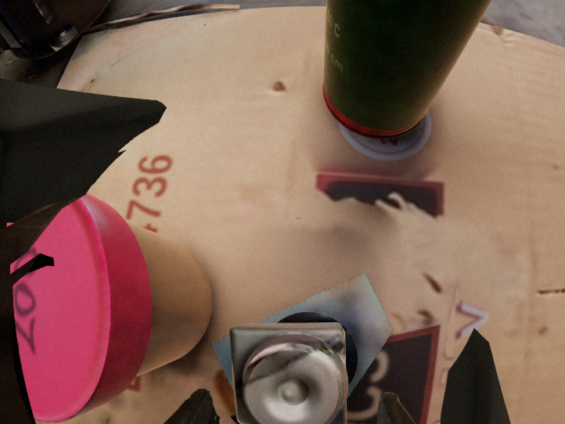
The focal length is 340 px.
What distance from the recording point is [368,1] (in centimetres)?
9.3

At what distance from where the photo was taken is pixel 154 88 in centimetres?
20.8

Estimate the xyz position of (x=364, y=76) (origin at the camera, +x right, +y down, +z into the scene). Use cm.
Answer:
(3.4, -5.8, 13.2)

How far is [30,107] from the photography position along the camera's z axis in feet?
0.05

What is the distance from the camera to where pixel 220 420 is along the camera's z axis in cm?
15.3

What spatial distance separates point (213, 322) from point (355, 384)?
0.08 metres

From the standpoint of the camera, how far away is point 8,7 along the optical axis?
161 millimetres

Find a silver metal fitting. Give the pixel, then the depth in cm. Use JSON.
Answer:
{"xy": [278, 365], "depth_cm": 10.0}

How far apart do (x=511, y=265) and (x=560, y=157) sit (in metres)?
0.09

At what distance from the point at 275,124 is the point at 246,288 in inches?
3.66

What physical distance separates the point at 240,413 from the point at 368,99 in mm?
143

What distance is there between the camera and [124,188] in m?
0.19

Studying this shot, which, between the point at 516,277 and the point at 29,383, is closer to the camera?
the point at 29,383

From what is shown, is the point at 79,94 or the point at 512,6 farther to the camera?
the point at 512,6

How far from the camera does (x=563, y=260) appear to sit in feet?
0.49

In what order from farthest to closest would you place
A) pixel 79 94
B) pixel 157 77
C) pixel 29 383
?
pixel 157 77, pixel 29 383, pixel 79 94

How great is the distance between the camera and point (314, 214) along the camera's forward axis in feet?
0.57

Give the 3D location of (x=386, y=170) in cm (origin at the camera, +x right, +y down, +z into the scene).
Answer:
(5.6, -2.3, 17.6)
